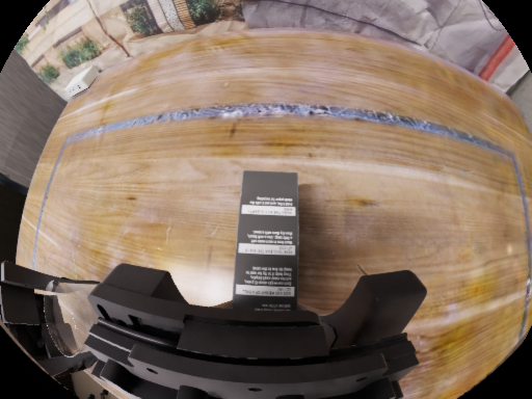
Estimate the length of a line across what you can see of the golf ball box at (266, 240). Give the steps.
Physical span ≈ 4.3 cm
Edge pixels: (236, 239), (299, 242)
Span in the image = sqrt((299 - 236)^2 + (242 - 239)^2) = 63 px
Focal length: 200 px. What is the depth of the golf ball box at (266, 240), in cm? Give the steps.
Depth = focal length * physical span / span in the image = 200 * 4.3 / 63 = 13.7 cm
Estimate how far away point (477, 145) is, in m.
0.196
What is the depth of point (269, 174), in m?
0.156
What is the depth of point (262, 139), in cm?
23.6
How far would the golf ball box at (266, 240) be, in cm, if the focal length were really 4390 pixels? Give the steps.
Depth = focal length * physical span / span in the image = 4390 * 4.3 / 63 = 299.6 cm
